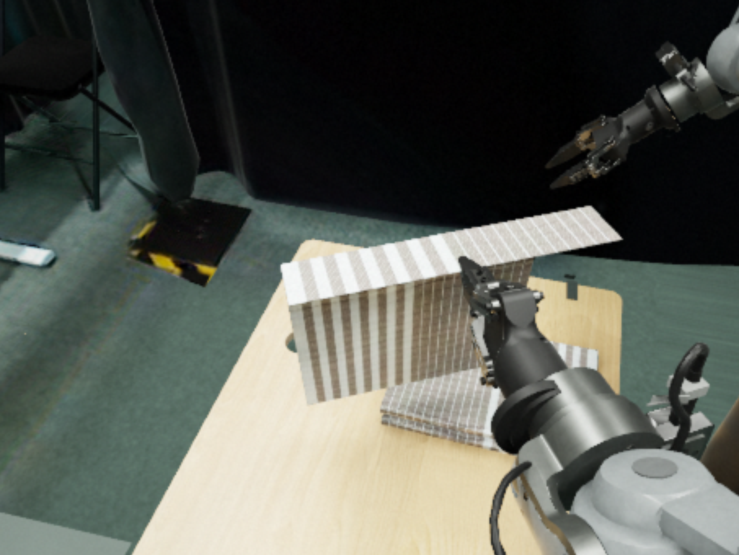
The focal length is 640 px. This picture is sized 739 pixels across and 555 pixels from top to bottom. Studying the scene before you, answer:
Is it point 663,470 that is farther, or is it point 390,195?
point 390,195

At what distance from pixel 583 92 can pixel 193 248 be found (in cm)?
131.4

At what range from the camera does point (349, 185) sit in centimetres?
218.9

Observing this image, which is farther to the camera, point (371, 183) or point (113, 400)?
point (371, 183)

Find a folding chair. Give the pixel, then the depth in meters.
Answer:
(54, 90), 2.116 meters

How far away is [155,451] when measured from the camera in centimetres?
163.9

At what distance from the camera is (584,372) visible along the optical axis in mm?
406

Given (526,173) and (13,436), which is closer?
(13,436)

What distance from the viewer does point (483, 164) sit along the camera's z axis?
203.3cm

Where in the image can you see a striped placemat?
(410, 310)

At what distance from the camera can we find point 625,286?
1988 millimetres

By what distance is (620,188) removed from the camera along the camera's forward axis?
1.898m

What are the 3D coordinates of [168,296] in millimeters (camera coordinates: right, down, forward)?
(-633, 60, 2031)

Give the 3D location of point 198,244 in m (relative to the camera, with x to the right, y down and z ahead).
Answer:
(-0.582, -0.113, 2.191)

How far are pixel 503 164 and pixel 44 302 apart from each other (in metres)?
1.504

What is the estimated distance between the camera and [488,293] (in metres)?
0.488

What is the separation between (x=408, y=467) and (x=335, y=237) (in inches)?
53.94

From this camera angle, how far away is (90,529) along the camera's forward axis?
1.498 m

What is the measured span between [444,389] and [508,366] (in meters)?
0.532
